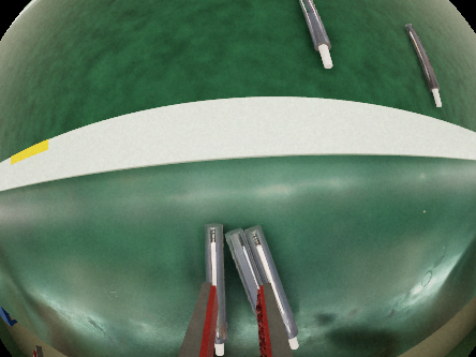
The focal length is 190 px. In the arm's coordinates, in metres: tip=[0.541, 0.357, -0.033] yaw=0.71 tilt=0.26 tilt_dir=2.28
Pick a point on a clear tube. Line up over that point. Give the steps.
Clear tube: pixel (247, 264)
Where the gripper would land: (237, 270)
Offset right in the picture ~ 0.007 m
Offset up in the picture ~ 0.011 m
Picture right, in the arm's axes = (cos(yaw), sin(yaw)) = (cos(0.71), sin(0.71)) = (0.758, 0.652)
Picture up, in the arm's axes = (-sin(yaw), cos(yaw)) = (-0.652, 0.758)
Move = offset right * picture right + offset up * picture up = 0.007 * (0.758, 0.652) + 0.011 * (-0.652, 0.758) = (-0.002, 0.013) m
Target = tip + move = (0.541, 0.357) + (-0.002, 0.013) = (0.539, 0.370) m
Distance to move = sqrt((-0.002)**2 + 0.013**2) = 0.013 m
Already lined up (within 0.02 m)? 0.013 < 0.02, so yes
